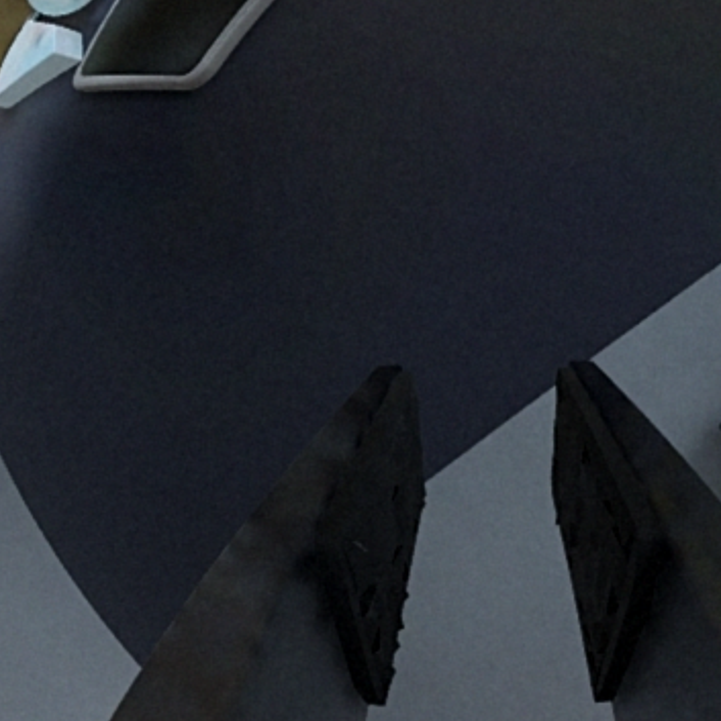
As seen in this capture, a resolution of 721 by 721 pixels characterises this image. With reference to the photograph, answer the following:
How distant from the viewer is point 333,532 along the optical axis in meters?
0.034

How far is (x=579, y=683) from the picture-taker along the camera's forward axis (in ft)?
2.814

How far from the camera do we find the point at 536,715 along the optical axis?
917mm

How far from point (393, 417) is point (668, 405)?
89.7cm

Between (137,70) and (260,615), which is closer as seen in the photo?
(260,615)

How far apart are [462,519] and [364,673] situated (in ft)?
3.237

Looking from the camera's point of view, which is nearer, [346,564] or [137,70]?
[346,564]

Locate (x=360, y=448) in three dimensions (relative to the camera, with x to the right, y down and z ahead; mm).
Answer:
(0, 9, 48)

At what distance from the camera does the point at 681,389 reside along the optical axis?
2.385 ft

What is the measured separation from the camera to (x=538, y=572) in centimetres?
88.2

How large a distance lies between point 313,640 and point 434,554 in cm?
105.6

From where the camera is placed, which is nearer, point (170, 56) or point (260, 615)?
point (260, 615)

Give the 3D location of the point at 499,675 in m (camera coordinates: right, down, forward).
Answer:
(0.333, 0.805, 0.949)

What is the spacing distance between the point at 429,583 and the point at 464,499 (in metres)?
0.247

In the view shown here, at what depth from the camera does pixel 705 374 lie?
2.307 feet

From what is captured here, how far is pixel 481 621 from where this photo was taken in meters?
0.953

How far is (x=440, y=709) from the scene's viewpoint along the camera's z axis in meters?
1.040
